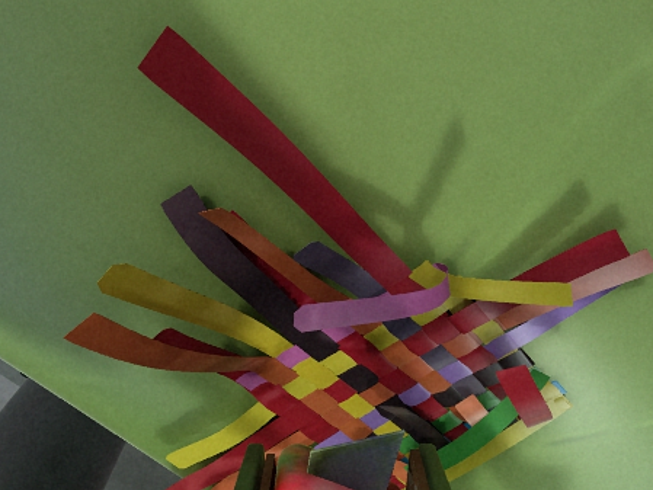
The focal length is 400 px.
Which of the multicoloured woven mat at pixel x=320, y=406 and the surface at x=444, y=259 is at the greater distance from the camera?
A: the multicoloured woven mat at pixel x=320, y=406 B: the surface at x=444, y=259
A
What is the depth value of the surface at x=96, y=138?
A: 299 mm B: 149 mm C: 74 mm
B
distance from camera to the surface at x=431, y=242?
A: 108 mm B: 268 mm C: 170 mm
C
Taking depth into account, what's the distance between the surface at x=444, y=259 and the multicoloured woven mat at pixel x=320, y=406?
A: 106 mm B: 55 mm C: 206 mm
A
